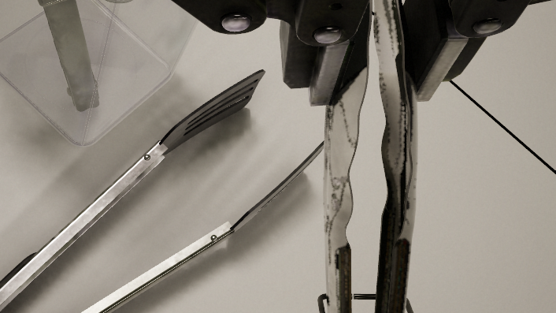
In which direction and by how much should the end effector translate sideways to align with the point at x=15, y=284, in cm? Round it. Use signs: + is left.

+16

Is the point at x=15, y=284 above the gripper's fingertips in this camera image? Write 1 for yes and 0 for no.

0

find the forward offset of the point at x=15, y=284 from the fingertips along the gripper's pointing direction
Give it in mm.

190

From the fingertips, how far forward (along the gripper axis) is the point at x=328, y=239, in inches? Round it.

1

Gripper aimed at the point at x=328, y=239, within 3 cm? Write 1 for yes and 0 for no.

0

